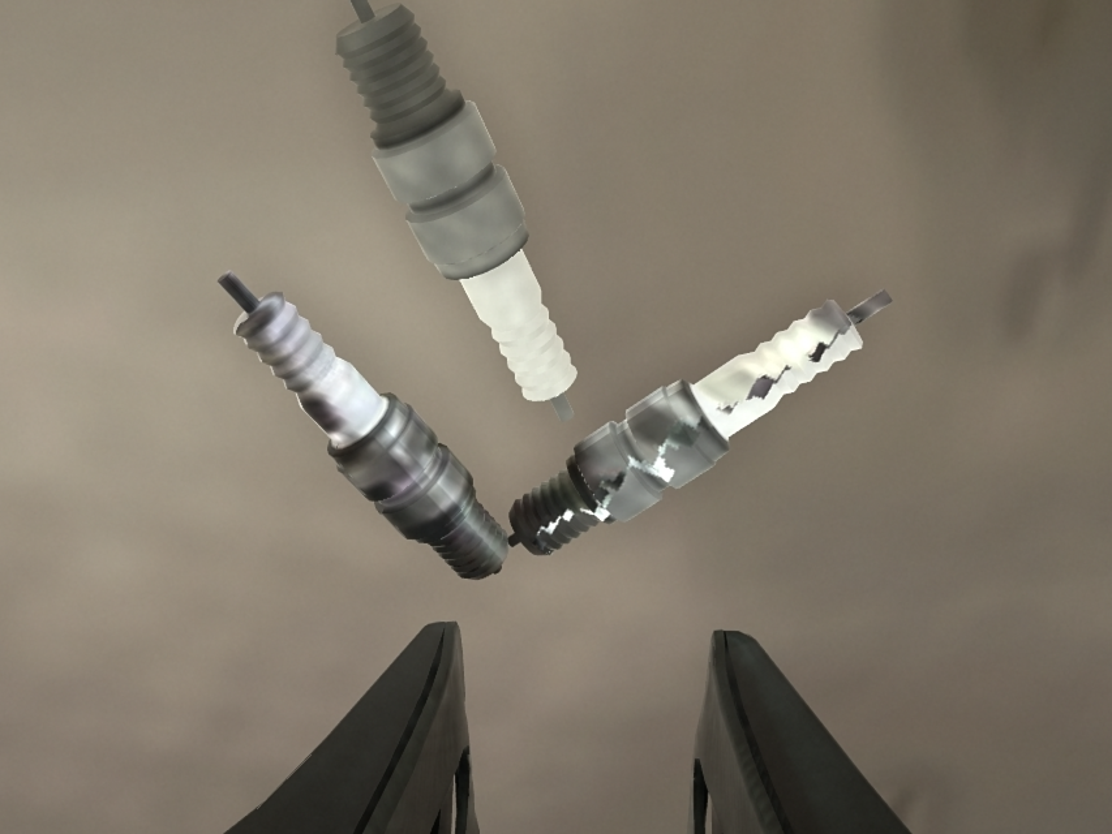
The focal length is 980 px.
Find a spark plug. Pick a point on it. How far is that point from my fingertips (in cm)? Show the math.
Where the fingertips would meet: at (577, 681), depth ~ 10.0 cm
Spark plug: at (472, 545), depth ~ 19.4 cm
Forward = object depth - fingertip depth = 19.4 - 10.0 = 9.4 cm
Right of the fingertips ~ -1.8 cm
Down from the fingertips ~ -0.2 cm
Total distance = sqrt(forward**2 + right**2 + down**2) = sqrt(9.4**2 + (-1.8)**2 + (-0.2)**2) = 9.6 cm
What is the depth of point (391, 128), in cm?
15.0
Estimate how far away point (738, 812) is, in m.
0.07
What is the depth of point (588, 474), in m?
0.19
